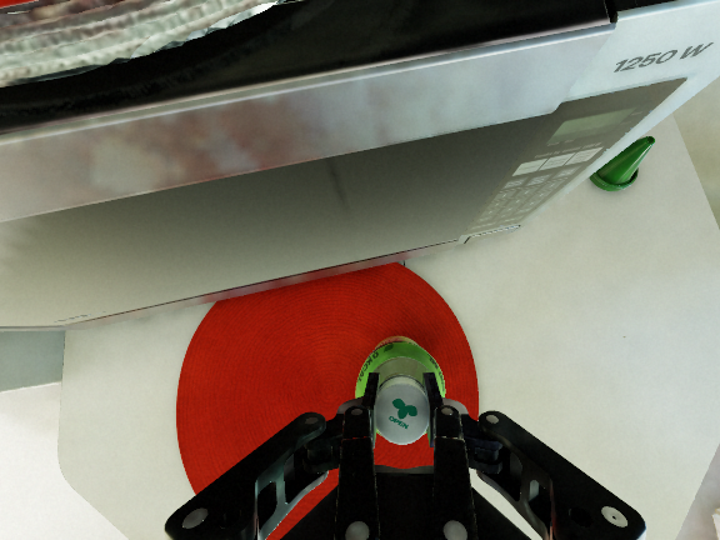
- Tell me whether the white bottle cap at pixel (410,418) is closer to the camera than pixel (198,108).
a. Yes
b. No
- b.
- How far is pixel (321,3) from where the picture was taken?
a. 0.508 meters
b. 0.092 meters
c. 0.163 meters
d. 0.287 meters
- b.
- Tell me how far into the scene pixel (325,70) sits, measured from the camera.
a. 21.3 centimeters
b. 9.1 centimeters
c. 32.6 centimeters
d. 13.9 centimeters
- b.
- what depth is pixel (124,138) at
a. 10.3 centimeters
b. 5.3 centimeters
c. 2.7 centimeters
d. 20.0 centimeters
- a.
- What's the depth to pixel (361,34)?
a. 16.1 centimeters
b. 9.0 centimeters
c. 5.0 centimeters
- b.
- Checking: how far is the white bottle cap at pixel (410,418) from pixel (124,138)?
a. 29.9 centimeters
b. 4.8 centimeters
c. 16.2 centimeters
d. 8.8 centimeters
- c.
